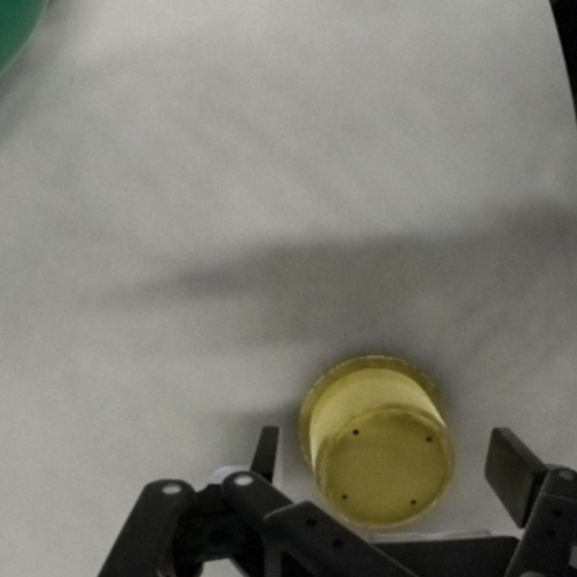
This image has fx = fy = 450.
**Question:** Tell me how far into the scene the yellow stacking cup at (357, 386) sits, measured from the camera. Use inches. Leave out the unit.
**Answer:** 6

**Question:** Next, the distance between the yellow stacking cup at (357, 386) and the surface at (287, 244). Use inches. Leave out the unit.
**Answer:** 3

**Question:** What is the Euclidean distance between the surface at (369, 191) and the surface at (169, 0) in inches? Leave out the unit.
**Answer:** 5

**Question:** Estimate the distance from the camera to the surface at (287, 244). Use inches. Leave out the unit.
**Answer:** 8

